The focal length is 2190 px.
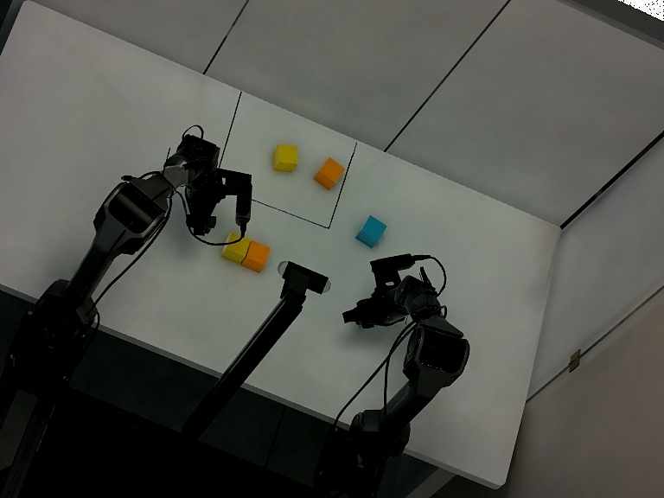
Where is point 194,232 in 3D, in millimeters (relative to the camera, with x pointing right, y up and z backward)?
(-252, 31, -4018)

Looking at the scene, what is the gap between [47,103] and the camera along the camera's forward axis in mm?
4249

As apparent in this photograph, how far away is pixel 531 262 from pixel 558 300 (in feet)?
0.418

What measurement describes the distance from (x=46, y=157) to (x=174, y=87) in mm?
317

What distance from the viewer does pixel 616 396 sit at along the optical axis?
3.938 meters

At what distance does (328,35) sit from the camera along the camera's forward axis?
162.96 inches

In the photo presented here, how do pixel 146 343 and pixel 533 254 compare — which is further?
pixel 533 254

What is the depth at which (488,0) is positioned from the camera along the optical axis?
153.33 inches

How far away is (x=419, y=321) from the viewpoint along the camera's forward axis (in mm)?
3873

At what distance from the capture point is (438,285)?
4.367 meters

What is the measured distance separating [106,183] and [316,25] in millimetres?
509

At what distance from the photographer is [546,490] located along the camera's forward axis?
13.605 ft

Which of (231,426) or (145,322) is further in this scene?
(231,426)

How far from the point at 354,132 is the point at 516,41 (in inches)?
21.54

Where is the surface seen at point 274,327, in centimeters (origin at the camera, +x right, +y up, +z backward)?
(-9.4, -12.8, -358.0)

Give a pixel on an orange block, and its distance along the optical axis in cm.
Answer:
[258, 256], 421.6 cm

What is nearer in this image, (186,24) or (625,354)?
(625,354)

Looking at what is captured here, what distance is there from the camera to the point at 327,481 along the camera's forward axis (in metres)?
4.049
